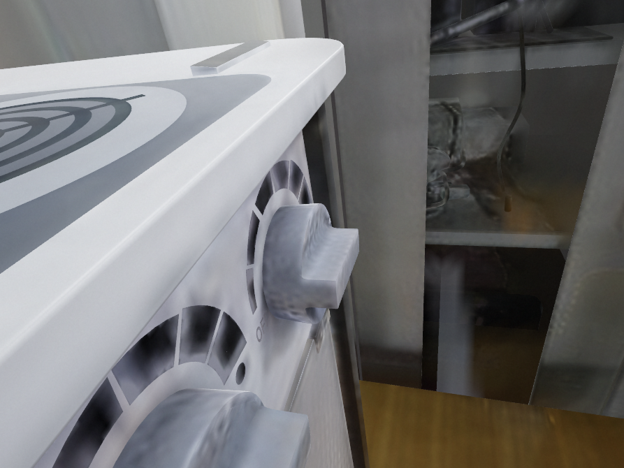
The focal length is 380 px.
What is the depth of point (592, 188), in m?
0.475
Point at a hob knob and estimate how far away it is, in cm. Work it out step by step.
Position in the image: (309, 242)
Endpoints: (300, 321), (318, 203)
Span in pixels = sqrt((318 - 300)^2 + (321 - 203)^2) = 119 px
Real span: about 3.8 cm
Distance from the camera = focal length * real span / span in pixels = 380 * 3.8 / 119 = 12.1 cm
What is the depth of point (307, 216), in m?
0.116
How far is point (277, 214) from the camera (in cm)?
12.0
